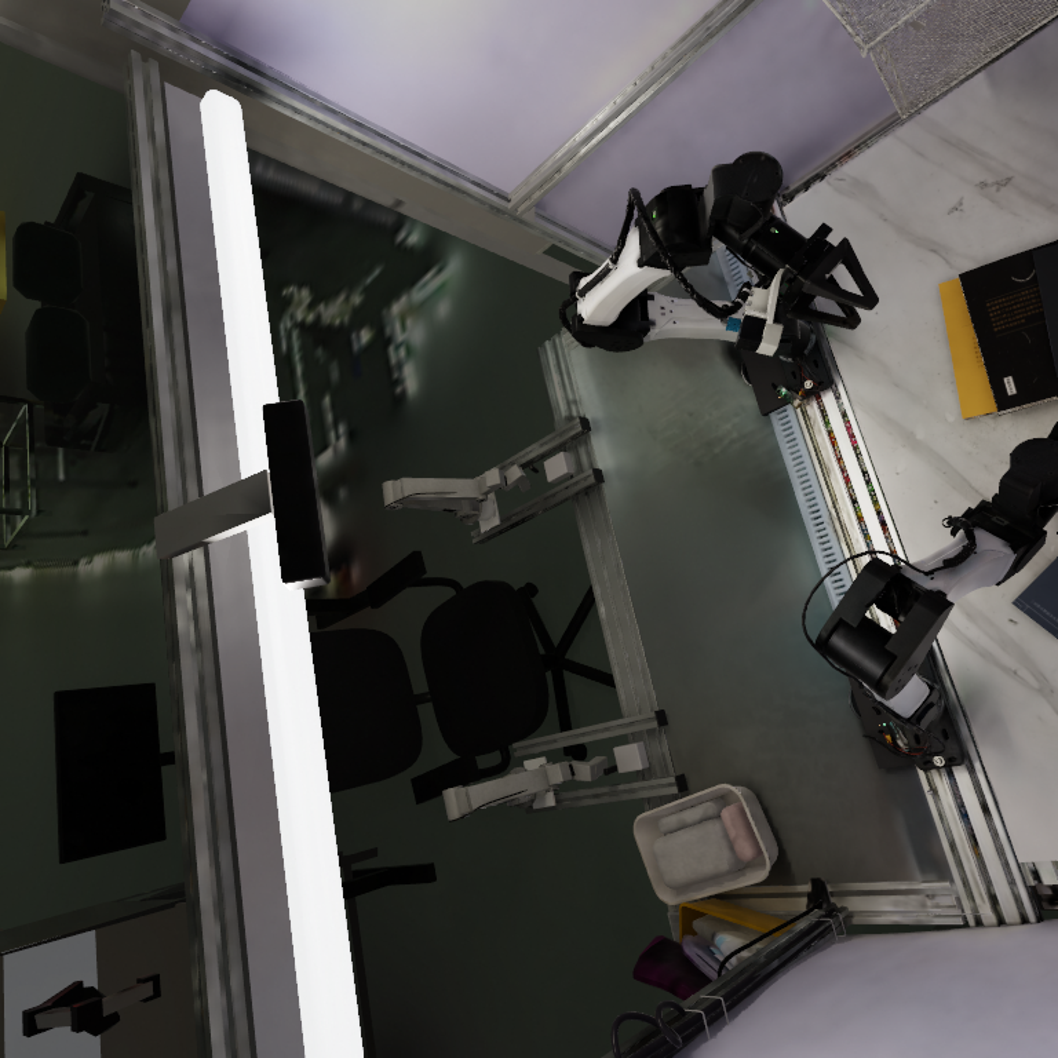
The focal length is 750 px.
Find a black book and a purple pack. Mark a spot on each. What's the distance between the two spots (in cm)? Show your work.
Black book: at (1029, 358), depth ≈ 102.3 cm
Purple pack: at (683, 981), depth ≈ 117.1 cm
Gap across the image ≈ 103.2 cm
Depth gap = 117.1 − 102.3 = 14.8 cm
Distance = √(gap across the image² + depth gap²) = √(103.2² + 14.8²) = 104.3 cm
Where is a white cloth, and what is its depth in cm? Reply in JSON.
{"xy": [677, 871], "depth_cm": 132.2}
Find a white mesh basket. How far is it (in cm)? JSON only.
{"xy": [875, 43], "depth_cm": 93.9}
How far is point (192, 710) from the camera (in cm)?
65.2
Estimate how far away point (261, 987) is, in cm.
60.7
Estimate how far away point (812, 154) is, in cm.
131.5
